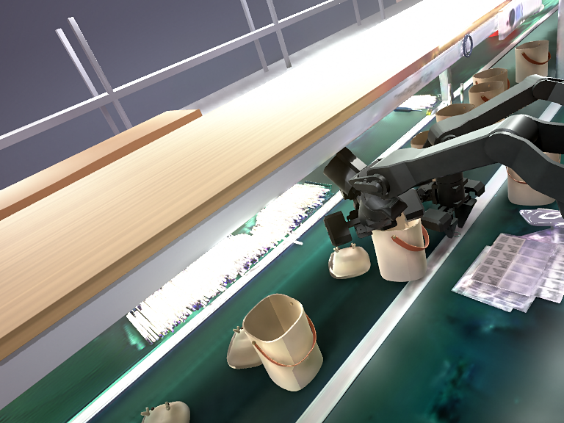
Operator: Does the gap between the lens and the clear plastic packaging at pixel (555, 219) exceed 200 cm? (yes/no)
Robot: no
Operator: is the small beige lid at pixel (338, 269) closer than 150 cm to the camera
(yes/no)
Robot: yes
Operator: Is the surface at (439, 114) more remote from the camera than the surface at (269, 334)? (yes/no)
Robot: yes
